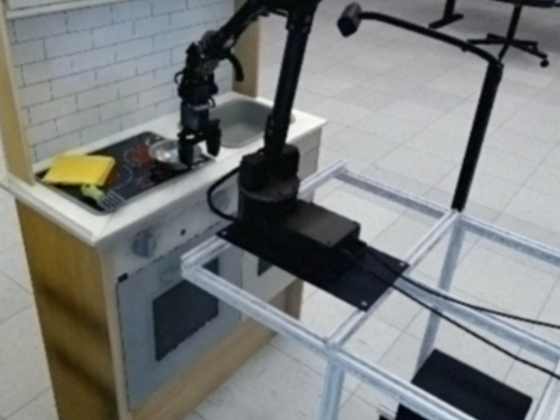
Can you tell how far the silver toy wok at [160, 154] is from the camera (centimetres)? Answer: 109.6 cm
Now determine: the surface at [238, 32] or the surface at [480, 408], which is farther from the camera? Answer: the surface at [480, 408]
Which one's nearer, the yellow folded cloth at [69, 167] or the surface at [73, 396]? Answer: the yellow folded cloth at [69, 167]
Of the two, the surface at [87, 90] and the surface at [350, 244], which one is farther back? Answer: the surface at [87, 90]
I need to know which of the surface at [6, 381] and the surface at [427, 389] is farther from the camera. Answer: the surface at [6, 381]
